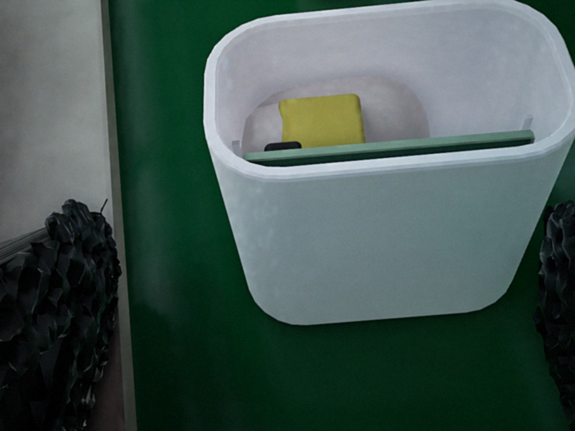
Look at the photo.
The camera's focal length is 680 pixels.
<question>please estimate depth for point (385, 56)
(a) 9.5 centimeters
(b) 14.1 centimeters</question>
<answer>a</answer>
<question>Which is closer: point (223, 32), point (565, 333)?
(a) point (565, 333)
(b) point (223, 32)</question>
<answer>a</answer>
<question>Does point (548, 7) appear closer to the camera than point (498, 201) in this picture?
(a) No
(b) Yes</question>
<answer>a</answer>
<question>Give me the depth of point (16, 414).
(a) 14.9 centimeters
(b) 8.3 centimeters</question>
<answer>b</answer>
